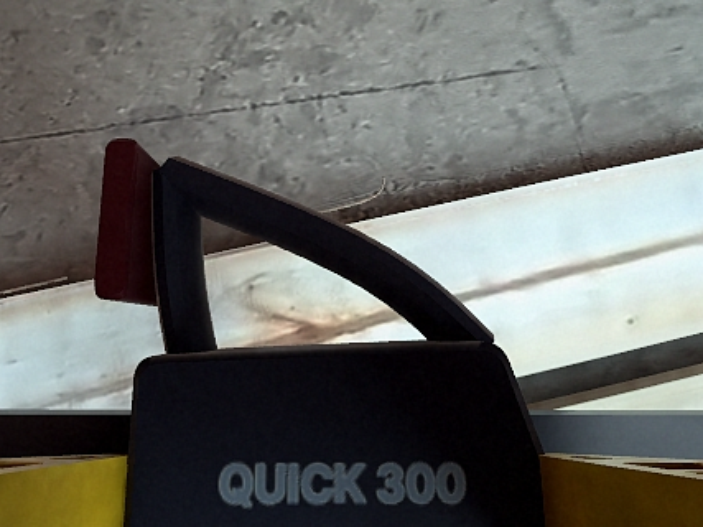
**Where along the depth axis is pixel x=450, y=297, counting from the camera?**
It's roughly 9 centimeters from the lens.

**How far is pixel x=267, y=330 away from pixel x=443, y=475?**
About 12 centimeters, straight-line.

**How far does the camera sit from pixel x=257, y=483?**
Looks like 7 centimeters.

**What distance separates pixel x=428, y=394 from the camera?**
I'd estimate 8 centimeters.

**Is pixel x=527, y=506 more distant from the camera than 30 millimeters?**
yes

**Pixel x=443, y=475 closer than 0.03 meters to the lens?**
no

